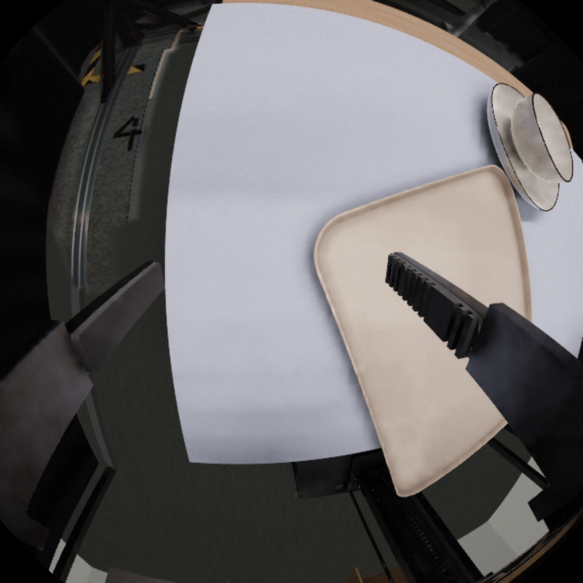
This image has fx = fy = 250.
camera range to the white bowl at [549, 161]: 0.147 m
the white bowl at [549, 161] / the point at [490, 434] distance: 0.381 m
the point at [378, 320] z-depth: 0.208 m
the point at [490, 434] range from camera: 0.263 m
distance from the point at [127, 299] to the point at [317, 416]: 0.202 m
the point at [317, 416] range from camera: 0.216 m
